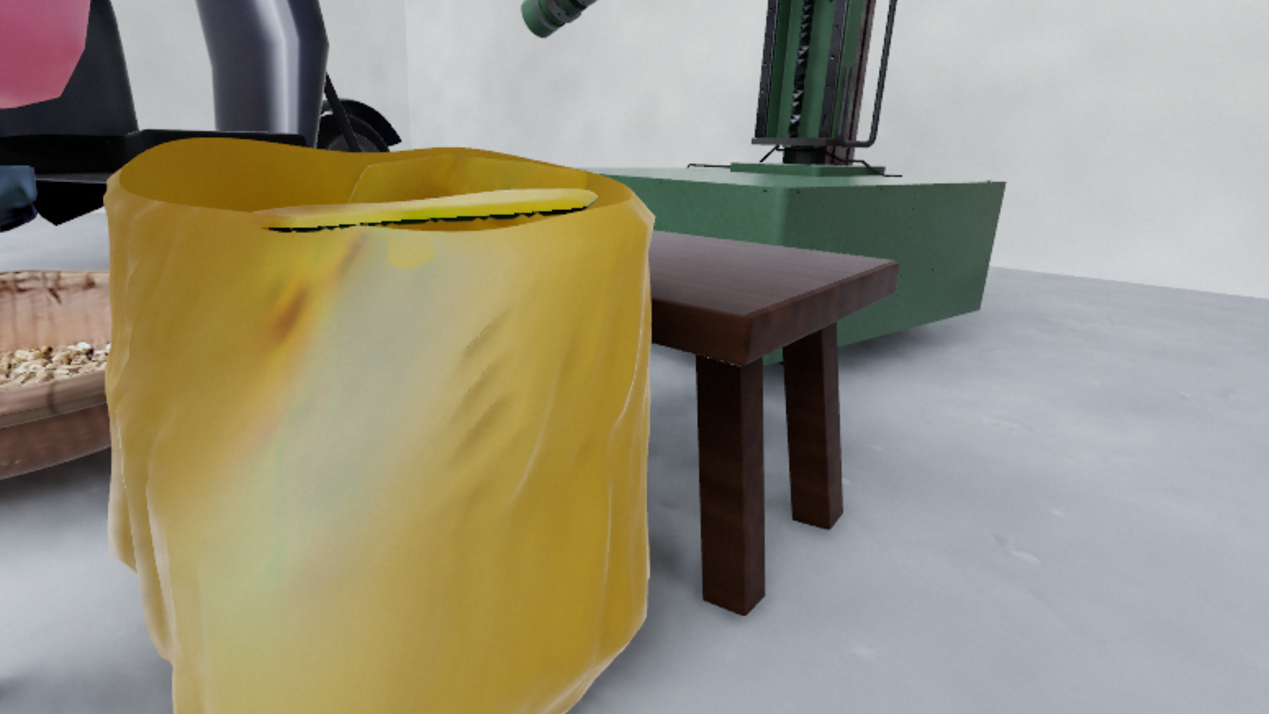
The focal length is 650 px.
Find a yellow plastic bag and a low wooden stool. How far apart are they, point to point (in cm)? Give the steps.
Yellow plastic bag: pixel (449, 464), depth ≈ 19.6 cm
Low wooden stool: pixel (732, 334), depth ≈ 30.0 cm
Offset across the image ≈ 12.1 cm
Depth offset = 30.0 − 19.6 = 10.4 cm
Straight-line distance = √(offset across the image² + depth offset²) = √(12.1² + 10.4²) = 16.0 cm
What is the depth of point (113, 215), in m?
0.313
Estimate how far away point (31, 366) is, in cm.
70.6
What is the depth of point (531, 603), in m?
0.245
